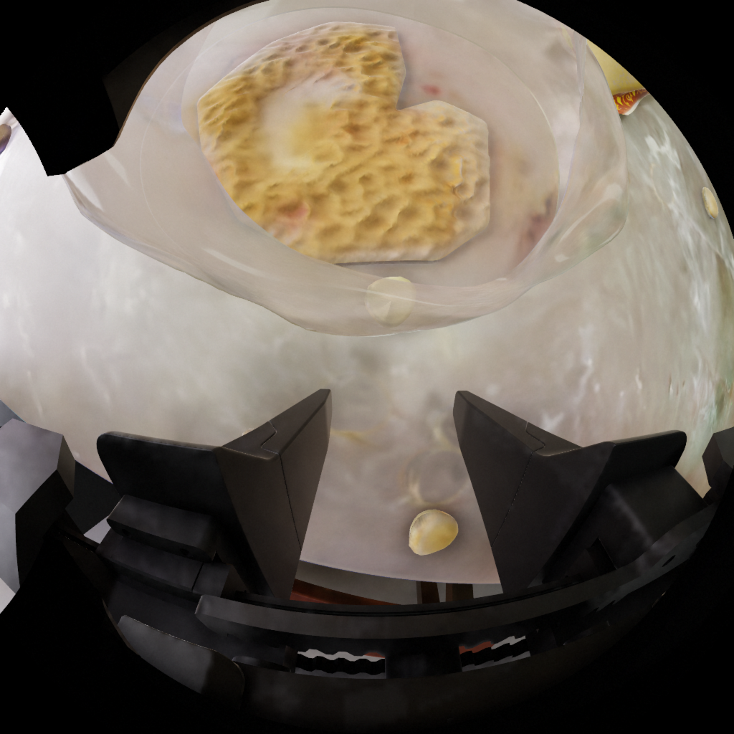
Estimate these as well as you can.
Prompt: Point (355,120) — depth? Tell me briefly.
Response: Point (355,120) appears at a camera distance of 11.6 cm.

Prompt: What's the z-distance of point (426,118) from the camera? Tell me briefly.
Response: The camera is separated from point (426,118) by 11.5 cm.

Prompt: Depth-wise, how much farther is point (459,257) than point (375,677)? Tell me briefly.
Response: Along the optical axis, point (459,257) is offset behind point (375,677) by 9.4 cm.

